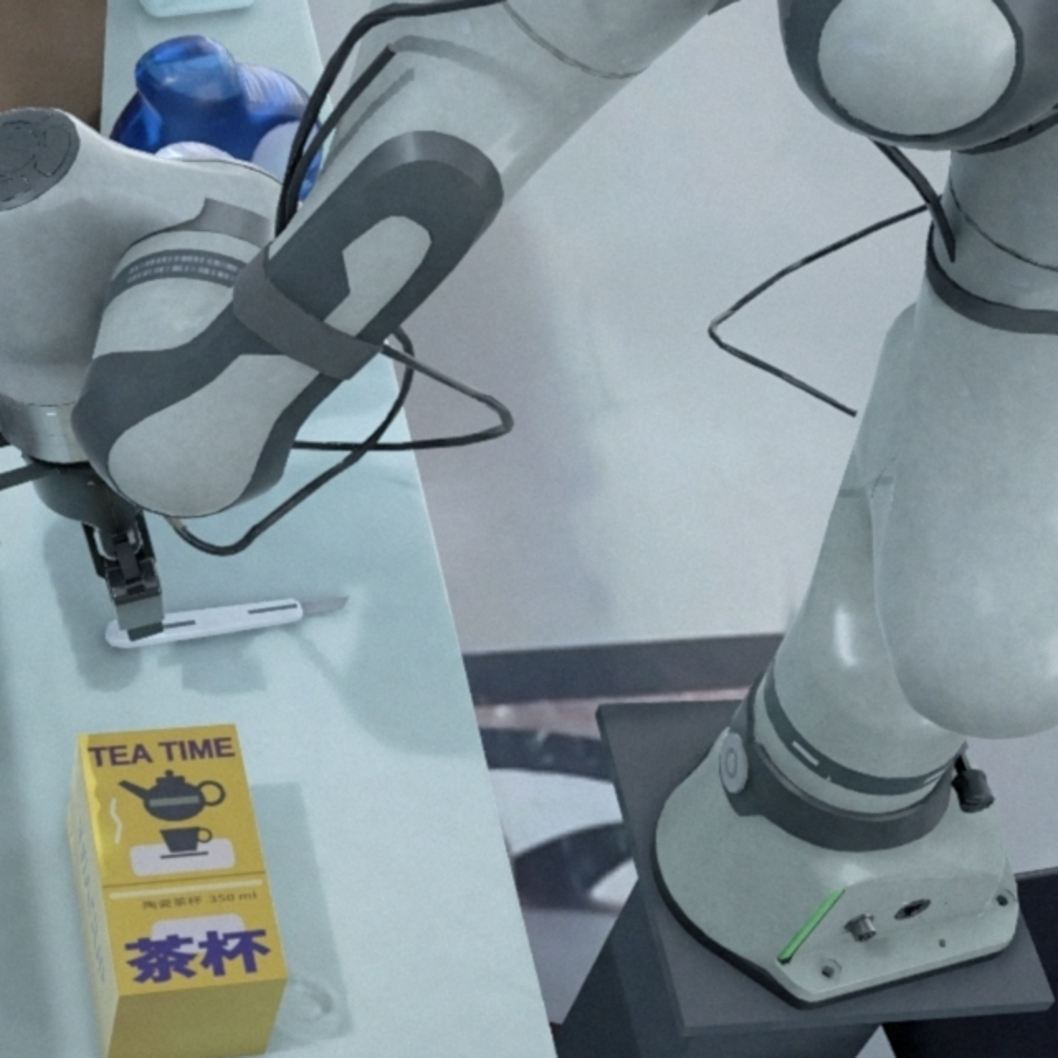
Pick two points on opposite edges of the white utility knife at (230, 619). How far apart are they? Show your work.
Physical size ≈ 15.4 cm
Endpoints: (105, 635), (343, 606)
Apparent size = √((343 - 105)² + (635 - 606)²) = 240 px
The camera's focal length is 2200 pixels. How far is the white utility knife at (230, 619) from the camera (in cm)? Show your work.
Depth = focal length · physical size / apparent size = 2200 · 15.4 / 240 = 141.2 cm
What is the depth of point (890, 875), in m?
1.23
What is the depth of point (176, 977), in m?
1.12
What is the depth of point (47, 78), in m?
1.29
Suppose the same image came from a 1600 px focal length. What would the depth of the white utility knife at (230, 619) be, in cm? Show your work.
Depth = focal length · physical size / apparent size = 1600 · 15.4 / 240 = 102.7 cm
